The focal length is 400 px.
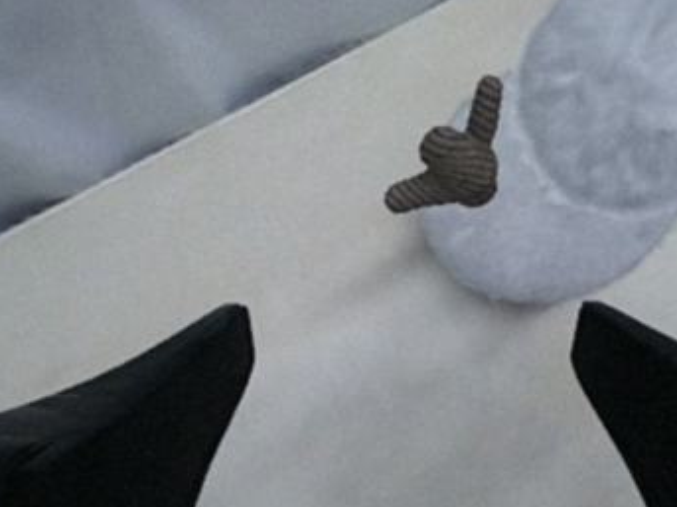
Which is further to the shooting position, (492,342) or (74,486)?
(492,342)

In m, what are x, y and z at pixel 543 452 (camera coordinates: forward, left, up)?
(0.236, -0.130, -0.120)

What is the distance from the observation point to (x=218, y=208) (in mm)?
314

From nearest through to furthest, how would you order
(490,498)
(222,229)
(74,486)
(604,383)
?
(74,486) < (604,383) < (490,498) < (222,229)

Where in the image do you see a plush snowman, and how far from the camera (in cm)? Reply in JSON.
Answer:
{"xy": [571, 141], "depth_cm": 12.8}

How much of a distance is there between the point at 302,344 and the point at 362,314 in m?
0.044

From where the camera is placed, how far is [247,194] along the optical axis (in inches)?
12.34

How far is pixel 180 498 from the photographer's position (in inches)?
3.63

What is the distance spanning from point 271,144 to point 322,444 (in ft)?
0.716

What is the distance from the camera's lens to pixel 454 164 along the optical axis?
14.3cm

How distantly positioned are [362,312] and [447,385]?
0.073m

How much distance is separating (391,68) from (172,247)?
223 millimetres

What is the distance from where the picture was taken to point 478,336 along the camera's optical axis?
260mm

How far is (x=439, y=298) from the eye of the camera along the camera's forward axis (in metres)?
0.270

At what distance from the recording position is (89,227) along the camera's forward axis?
0.324m

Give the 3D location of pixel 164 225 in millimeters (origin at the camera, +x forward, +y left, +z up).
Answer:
(316, 120, 24)

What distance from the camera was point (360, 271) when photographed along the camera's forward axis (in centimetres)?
28.4
